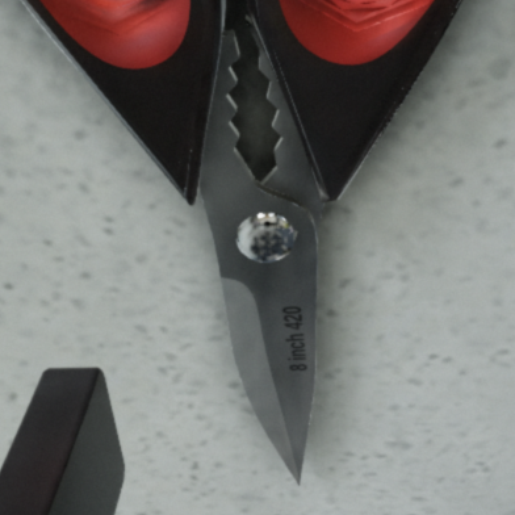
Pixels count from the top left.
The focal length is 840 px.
Measured sideways from the fingers, the position of the point at (143, 482) is 62 mm left.
The estimated depth of the point at (143, 482) from the camera is 257 mm.
